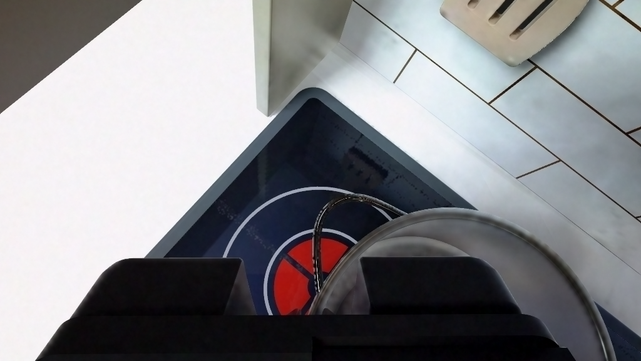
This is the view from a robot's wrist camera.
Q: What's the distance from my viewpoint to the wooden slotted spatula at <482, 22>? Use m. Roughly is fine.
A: 0.14 meters
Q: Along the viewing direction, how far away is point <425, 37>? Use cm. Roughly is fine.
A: 19 centimeters
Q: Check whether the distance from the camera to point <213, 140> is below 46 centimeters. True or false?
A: True
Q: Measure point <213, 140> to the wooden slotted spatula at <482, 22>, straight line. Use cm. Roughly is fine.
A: 15 centimeters
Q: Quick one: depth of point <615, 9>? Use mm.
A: 131 millimeters
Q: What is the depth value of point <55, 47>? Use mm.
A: 784 millimeters
